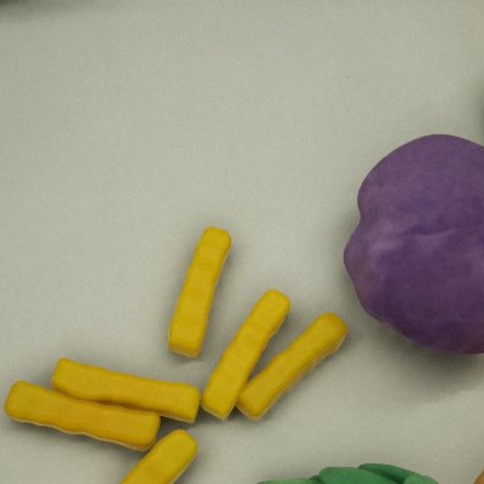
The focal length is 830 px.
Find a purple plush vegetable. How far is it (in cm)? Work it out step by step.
Pixel: (428, 195)
Edges: (420, 136), (450, 353)
Size in the image = √((450 − 420)² + (353 − 136)²) = 219 px
True size ≈ 8.4 cm
Depth = focal length × true size / size in the image = 830 × 8.4 / 219 = 31.8 cm
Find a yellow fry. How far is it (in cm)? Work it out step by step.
Pixel: (241, 355)
Edges: (209, 412), (279, 291)
Size in the image = √((279 − 209)² + (412 − 291)²) = 140 px
True size ≈ 5.3 cm
Depth = focal length × true size / size in the image = 830 × 5.3 / 140 = 31.4 cm
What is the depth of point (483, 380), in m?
0.343
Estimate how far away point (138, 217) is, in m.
0.335
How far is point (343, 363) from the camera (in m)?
0.331
